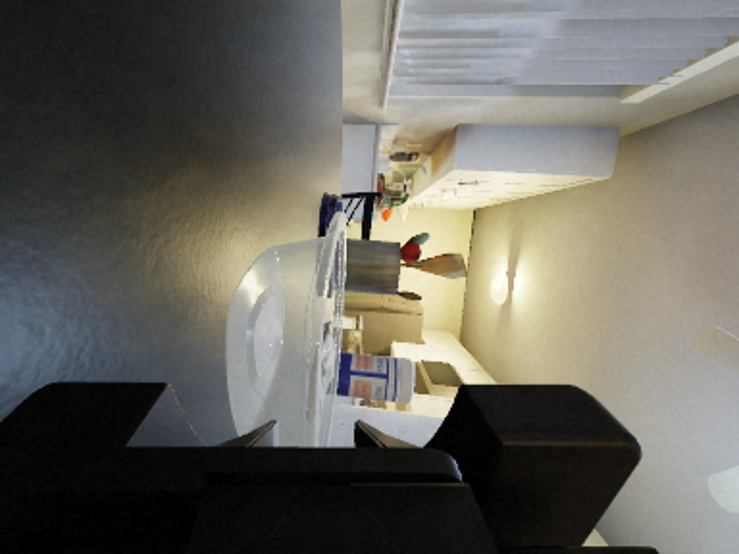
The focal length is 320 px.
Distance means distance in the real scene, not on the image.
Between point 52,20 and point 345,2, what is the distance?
1.241 metres

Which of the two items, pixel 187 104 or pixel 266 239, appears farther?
pixel 266 239

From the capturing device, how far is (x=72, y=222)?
0.066 metres

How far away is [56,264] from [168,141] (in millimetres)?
58

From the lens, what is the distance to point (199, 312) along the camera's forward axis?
0.131 m

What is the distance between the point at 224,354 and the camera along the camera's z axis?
0.529ft

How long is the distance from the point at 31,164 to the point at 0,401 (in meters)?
0.049

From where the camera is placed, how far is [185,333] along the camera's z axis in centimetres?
12.1

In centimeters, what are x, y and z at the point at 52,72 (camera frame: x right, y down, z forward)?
(-6.9, -4.4, 5.9)

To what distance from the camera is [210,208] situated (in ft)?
0.442

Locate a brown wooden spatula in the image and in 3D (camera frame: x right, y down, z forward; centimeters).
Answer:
(437, 266), at (13.9, -2.3, 73.5)

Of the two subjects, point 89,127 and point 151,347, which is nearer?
point 89,127

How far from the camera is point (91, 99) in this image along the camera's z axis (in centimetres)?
6.9

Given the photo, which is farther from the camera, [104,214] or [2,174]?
[104,214]

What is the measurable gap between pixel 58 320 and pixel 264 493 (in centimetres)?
7.0

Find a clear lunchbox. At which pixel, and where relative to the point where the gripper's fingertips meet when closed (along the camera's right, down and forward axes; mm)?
[270,372], offset (-25, -23, 7)

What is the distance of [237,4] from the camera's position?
148 millimetres

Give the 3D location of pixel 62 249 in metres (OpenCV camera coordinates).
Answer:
(-0.072, -0.006, 0.064)

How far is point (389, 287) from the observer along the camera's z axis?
0.755 metres
